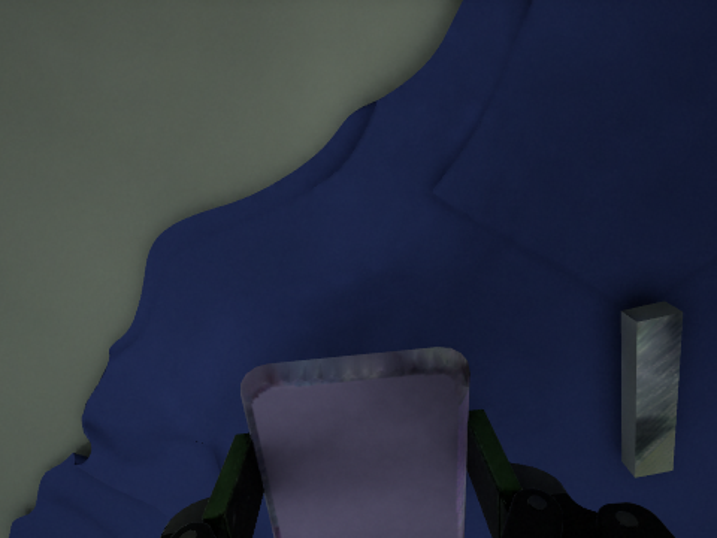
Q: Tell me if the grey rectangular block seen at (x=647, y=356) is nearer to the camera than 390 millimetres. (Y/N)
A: Y
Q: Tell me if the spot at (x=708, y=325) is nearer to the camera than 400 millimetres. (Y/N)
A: Y
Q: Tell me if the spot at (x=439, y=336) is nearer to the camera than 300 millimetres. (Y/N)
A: Y
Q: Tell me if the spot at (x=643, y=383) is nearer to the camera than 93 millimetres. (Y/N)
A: N
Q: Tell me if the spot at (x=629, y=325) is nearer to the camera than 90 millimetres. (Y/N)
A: N
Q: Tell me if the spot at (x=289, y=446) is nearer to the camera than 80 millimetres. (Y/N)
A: N
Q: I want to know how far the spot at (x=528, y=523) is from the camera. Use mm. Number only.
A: 95
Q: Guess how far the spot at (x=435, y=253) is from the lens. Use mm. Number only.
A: 196
